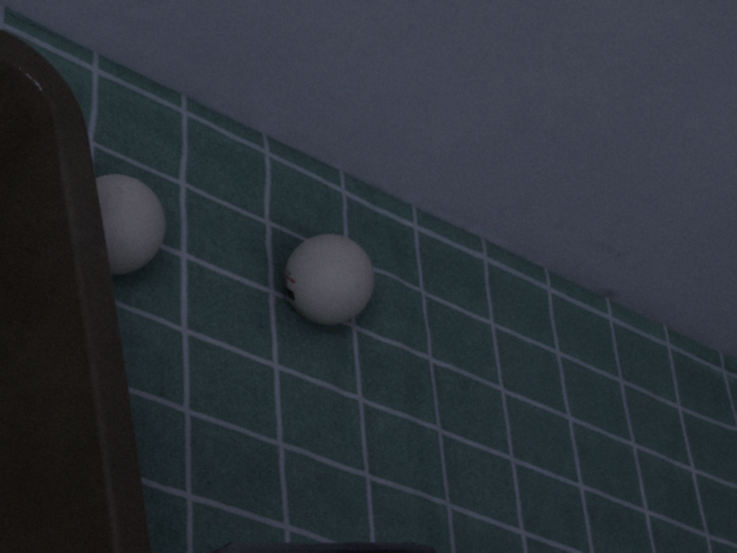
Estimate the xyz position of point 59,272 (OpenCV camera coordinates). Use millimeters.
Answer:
(-102, -1, 585)

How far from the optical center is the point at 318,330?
0.796 meters

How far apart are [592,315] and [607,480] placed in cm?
10.7

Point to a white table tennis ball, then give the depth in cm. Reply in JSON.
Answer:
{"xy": [332, 267], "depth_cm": 76.8}

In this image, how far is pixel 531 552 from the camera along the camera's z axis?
81.8 cm

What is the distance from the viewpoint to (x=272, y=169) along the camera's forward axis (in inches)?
32.65

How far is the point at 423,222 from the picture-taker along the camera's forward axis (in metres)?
0.894

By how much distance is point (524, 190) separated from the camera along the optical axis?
2.956ft

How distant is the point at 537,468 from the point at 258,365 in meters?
0.170

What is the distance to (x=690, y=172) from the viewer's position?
2.956 feet

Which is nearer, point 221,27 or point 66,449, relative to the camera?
point 66,449

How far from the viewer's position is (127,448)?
0.554 meters

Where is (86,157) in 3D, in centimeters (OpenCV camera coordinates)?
(-9.7, -4.1, 61.2)

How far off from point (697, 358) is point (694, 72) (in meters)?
0.225

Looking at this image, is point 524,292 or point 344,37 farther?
point 524,292

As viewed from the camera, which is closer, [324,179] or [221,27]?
[221,27]

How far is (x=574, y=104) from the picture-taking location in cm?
85.1

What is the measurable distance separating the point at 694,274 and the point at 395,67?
0.248 meters
